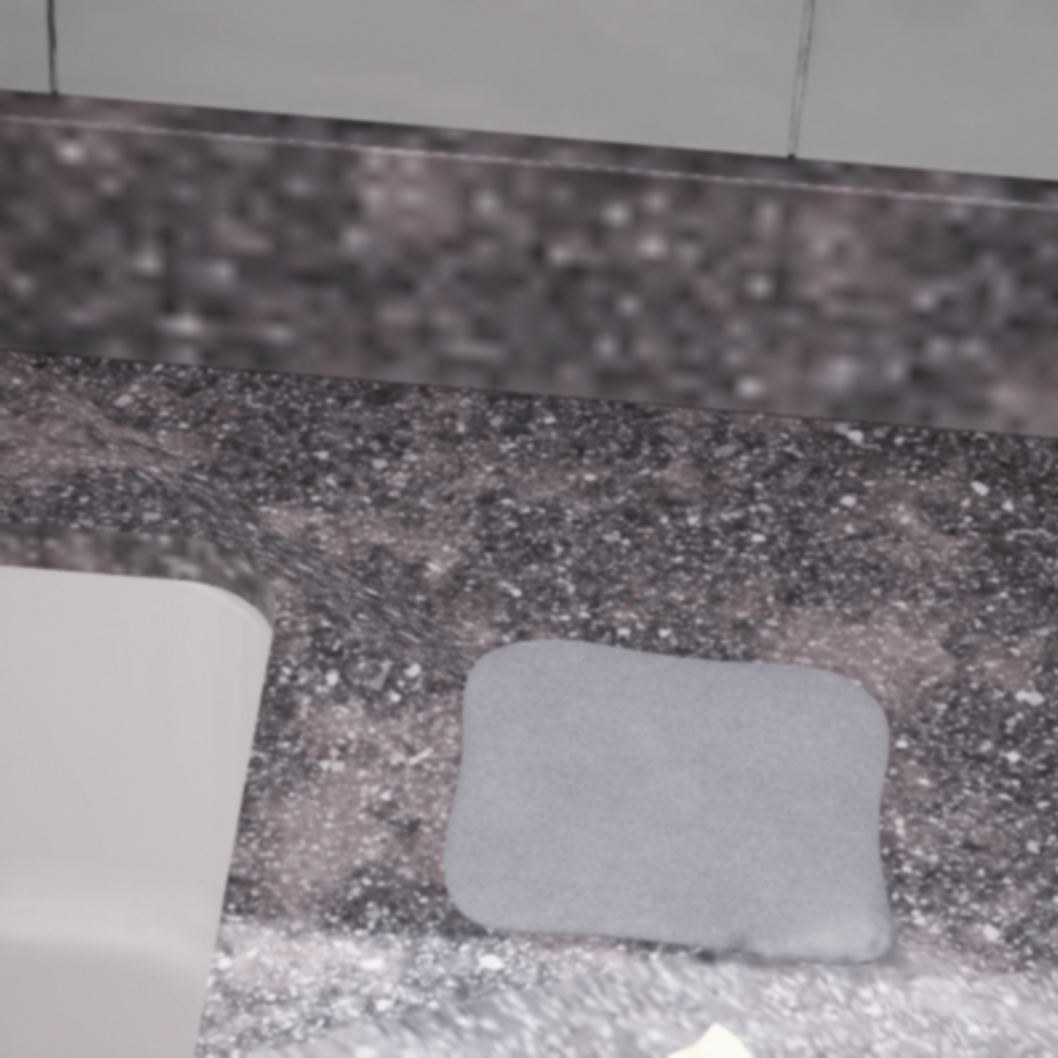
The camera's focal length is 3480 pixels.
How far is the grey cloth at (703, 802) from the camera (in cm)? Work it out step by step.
Real size ≈ 13.2 cm
Opposite edges: (459, 777), (879, 821)
Apparent size = √((879 − 459)² + (821 − 777)²) = 422 px
Depth = focal length × real size ÷ apparent size = 3480 × 13.2 ÷ 422 = 108.9 cm
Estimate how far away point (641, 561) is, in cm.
117.6
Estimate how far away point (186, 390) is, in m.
1.22
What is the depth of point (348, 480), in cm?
119.5
